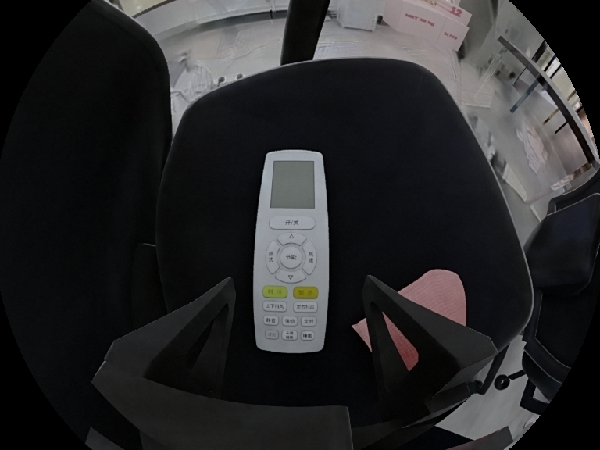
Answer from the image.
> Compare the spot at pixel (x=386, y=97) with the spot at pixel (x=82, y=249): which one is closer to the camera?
the spot at pixel (x=82, y=249)
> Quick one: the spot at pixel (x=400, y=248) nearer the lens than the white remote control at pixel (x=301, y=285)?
no
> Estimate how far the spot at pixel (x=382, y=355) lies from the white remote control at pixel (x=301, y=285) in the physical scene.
roughly 2.7 in
